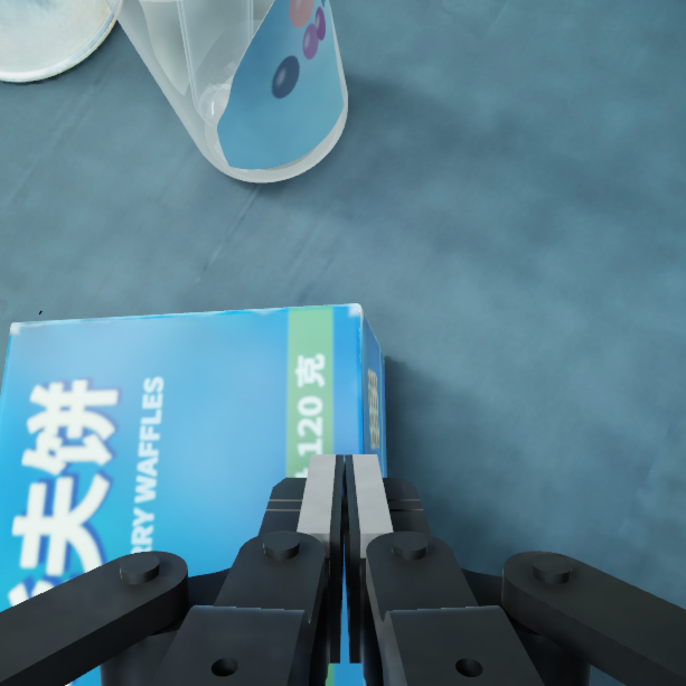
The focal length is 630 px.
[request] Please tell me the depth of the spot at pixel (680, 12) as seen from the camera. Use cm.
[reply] 22.2 centimeters
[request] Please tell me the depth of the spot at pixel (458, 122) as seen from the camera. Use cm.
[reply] 22.2 centimeters
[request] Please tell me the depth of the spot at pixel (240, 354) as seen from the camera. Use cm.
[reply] 15.5 centimeters
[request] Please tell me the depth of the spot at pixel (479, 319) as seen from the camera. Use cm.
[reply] 20.2 centimeters
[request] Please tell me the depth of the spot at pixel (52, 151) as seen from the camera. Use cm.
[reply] 24.3 centimeters
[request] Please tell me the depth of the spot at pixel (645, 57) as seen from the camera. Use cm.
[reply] 21.9 centimeters
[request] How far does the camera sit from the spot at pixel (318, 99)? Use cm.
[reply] 19.0 centimeters
